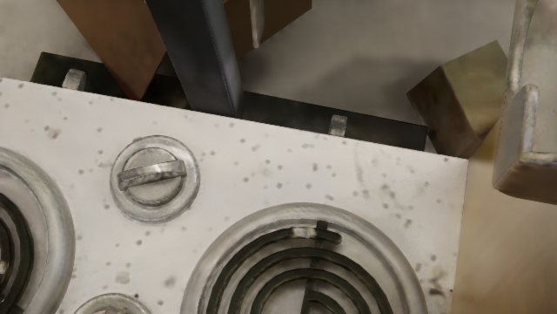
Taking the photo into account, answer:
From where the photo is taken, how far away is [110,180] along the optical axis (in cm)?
38.4

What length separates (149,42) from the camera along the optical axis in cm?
88.7

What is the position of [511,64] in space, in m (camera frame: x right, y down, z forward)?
(0.060, -0.023, 0.167)

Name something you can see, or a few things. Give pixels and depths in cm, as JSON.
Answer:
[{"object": "stove knob", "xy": [150, 179], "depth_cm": 37.3}]

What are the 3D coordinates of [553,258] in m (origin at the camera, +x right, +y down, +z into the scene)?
(0.087, 0.032, 0.207)

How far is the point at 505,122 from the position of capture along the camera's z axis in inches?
6.26

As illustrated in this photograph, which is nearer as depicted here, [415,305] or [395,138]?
[415,305]

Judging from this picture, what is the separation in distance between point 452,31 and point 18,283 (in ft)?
2.722

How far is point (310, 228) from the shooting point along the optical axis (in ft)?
1.172

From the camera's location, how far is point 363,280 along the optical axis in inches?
13.67

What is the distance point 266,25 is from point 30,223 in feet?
2.218

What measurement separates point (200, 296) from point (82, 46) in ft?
2.586

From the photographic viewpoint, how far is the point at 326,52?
1.025 meters

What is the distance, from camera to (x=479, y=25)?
102.6 cm

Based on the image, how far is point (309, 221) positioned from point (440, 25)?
2.444 ft

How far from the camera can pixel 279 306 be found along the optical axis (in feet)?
1.169

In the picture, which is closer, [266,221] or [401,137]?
[266,221]

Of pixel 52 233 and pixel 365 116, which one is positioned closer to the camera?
pixel 52 233
